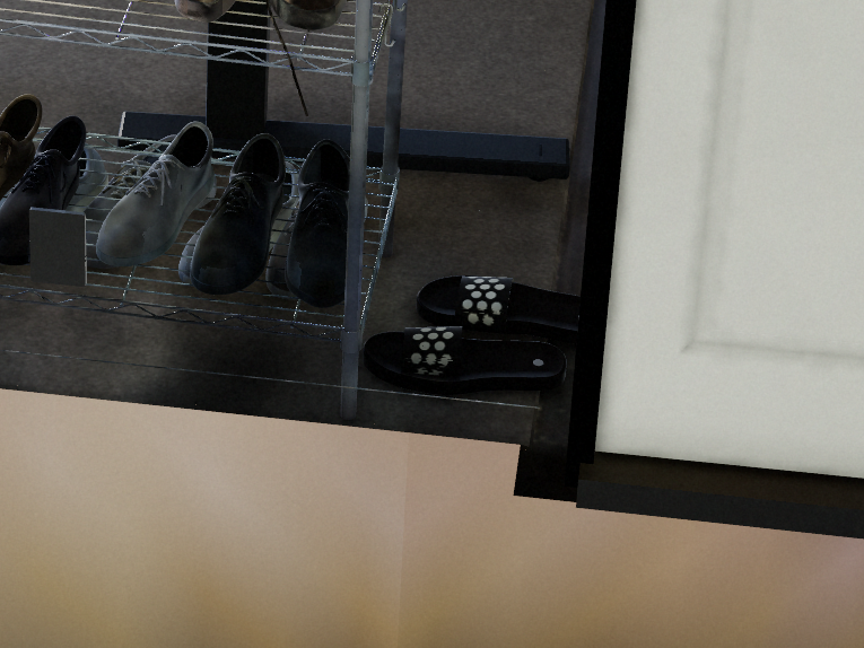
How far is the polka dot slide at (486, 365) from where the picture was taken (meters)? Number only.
4.72
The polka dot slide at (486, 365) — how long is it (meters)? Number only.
0.29
